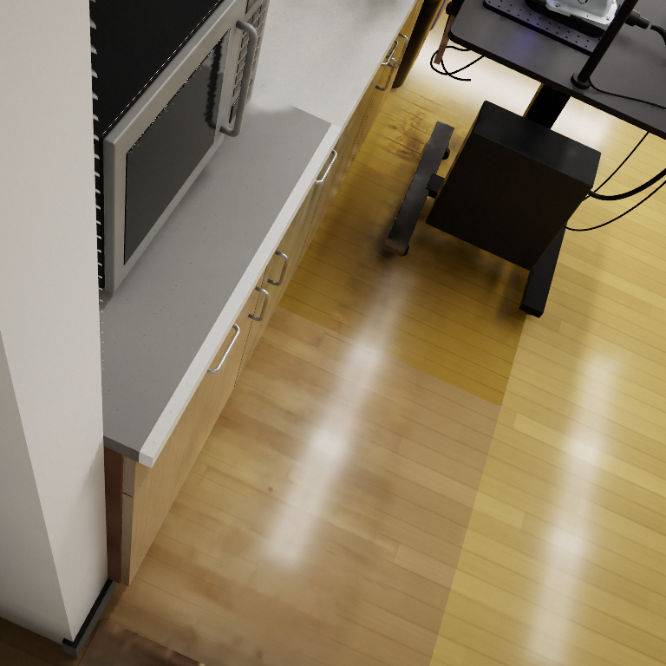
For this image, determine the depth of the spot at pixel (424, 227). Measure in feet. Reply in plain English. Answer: 8.4 feet, roughly.
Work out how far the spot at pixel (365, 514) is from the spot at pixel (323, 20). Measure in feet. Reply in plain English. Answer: About 3.9 feet.
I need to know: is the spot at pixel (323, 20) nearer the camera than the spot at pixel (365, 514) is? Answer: Yes.
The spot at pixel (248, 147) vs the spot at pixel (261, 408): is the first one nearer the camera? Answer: Yes.
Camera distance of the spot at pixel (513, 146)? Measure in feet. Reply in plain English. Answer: Estimated at 6.9 feet.
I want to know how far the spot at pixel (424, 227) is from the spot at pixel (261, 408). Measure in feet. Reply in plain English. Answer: I'd say 2.9 feet.
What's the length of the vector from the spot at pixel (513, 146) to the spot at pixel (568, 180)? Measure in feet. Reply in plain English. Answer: The distance is about 0.6 feet.
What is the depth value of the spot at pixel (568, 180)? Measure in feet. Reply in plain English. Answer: Roughly 6.9 feet.
